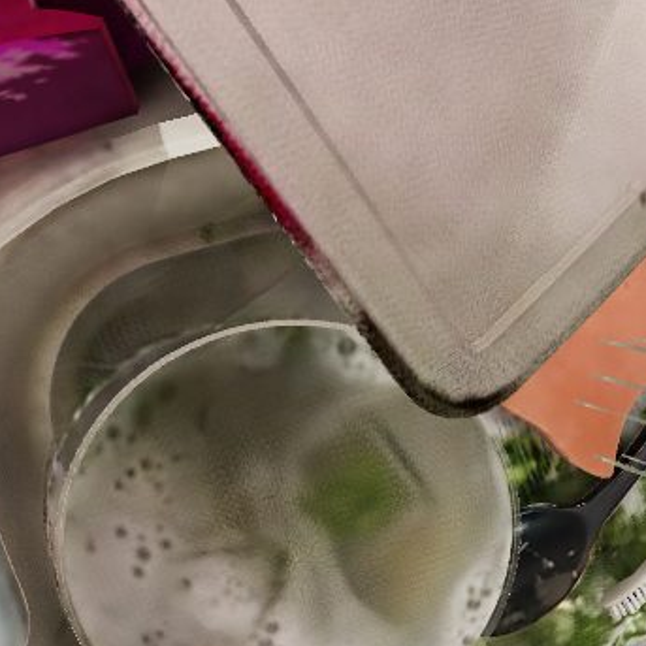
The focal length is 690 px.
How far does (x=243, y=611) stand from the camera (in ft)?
0.781

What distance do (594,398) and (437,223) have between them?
230mm

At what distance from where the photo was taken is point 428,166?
3.86 inches

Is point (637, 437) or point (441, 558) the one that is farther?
point (637, 437)

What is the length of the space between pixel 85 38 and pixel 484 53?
5.8 centimetres

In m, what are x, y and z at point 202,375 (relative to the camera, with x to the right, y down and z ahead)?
(-0.041, 0.018, 0.231)

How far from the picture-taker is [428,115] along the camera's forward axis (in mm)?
96

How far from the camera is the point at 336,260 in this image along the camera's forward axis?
3.74 inches

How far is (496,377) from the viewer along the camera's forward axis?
112 mm

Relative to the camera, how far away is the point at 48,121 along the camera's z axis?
0.316ft

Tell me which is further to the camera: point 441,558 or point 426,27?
point 441,558

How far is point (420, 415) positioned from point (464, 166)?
154 mm

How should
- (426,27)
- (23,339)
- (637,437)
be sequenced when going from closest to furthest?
(426,27) → (23,339) → (637,437)

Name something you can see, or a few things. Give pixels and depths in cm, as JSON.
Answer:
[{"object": "round container", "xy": [285, 526], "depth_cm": 23.9}, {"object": "white toothbrush", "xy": [618, 599], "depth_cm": 31.7}]

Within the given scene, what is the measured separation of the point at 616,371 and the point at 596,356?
1.4 cm

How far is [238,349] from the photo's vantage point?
0.762ft

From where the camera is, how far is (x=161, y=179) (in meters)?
0.151

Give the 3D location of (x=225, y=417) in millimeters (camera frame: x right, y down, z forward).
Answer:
(-34, 32, 233)
